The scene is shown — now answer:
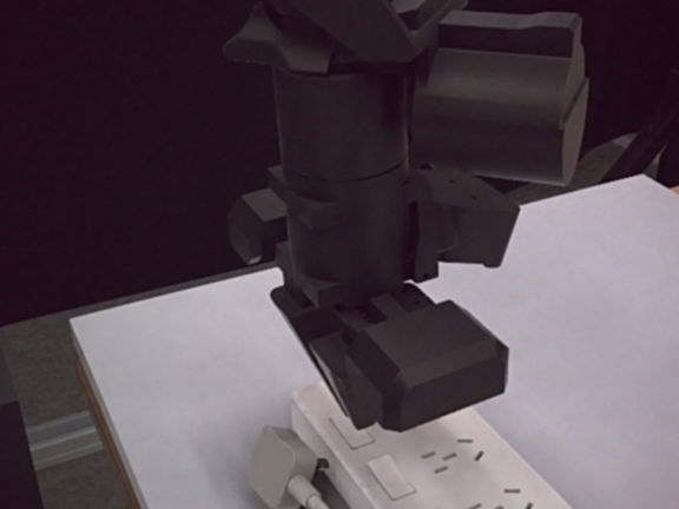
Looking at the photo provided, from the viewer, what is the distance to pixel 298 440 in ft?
1.76

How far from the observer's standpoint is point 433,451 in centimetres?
53.5

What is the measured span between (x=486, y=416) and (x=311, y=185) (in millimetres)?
227

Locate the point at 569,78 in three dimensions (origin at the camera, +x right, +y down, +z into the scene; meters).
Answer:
(0.088, -0.068, 0.388)

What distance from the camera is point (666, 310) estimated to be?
2.264 ft

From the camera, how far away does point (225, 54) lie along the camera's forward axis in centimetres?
43.1

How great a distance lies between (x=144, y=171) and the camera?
1.79 metres

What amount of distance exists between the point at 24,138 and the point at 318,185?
1.36m

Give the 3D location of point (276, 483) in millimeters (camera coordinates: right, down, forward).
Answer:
(-33, 118, 523)

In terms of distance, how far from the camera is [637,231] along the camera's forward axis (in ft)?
2.58

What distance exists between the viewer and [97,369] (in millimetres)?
651

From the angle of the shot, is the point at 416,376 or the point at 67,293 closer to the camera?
the point at 416,376

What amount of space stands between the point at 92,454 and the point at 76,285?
1.357 feet

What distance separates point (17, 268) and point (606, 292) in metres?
1.30

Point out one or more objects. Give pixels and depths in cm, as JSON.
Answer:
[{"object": "power plug", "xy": [285, 478], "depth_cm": 51.8}]

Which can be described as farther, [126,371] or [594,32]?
[594,32]

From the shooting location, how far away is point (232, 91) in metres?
1.79

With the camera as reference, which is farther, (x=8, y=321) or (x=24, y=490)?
(x=8, y=321)
